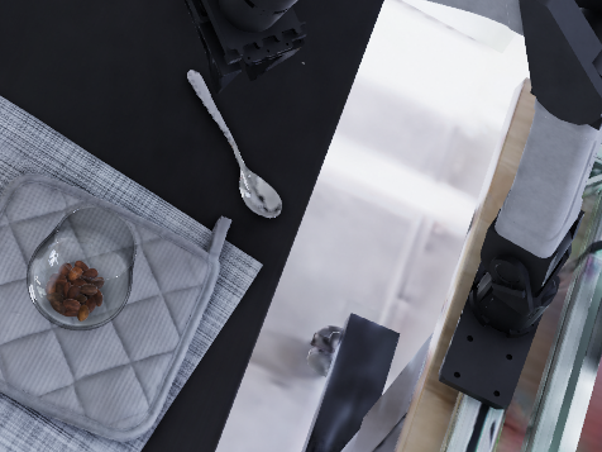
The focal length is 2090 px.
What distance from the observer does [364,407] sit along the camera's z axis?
259.0 centimetres

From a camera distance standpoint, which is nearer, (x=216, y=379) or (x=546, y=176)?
(x=546, y=176)

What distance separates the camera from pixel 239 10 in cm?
180.2

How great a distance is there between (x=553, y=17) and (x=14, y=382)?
577mm

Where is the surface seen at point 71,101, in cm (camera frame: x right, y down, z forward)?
(-21.4, -11.6, 194.5)

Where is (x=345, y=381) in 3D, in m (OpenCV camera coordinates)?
(0.056, 0.194, 2.598)

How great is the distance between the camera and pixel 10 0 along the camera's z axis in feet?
6.480

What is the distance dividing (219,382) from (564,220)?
0.342 m

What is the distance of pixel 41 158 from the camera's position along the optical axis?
1908 mm

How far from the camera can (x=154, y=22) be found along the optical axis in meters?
2.010

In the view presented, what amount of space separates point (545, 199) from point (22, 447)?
49.2 centimetres

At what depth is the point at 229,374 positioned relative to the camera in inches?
73.52

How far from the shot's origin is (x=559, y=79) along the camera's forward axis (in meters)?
1.597

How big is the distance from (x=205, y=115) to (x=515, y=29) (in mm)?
456

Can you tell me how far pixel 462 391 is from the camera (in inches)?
74.43

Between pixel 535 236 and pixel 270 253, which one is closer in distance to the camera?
pixel 535 236

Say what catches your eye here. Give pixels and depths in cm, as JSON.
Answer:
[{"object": "silver spoon", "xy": [253, 199], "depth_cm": 195.1}, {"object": "clear glass", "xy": [76, 295], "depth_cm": 175.6}]

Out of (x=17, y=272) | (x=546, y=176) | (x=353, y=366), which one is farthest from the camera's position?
(x=353, y=366)
